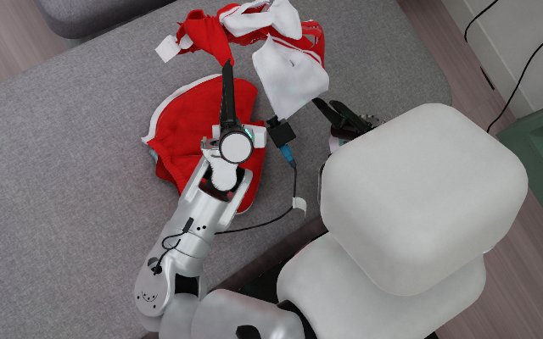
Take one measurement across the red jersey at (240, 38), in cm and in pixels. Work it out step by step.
Physical size ≈ 24.0 cm
Opposite edges: (190, 12), (329, 84)
Size in pixels = √((329 − 190)² + (84 − 12)²) = 157 px
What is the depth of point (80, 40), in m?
1.261
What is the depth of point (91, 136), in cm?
102.4
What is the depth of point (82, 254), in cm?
98.2
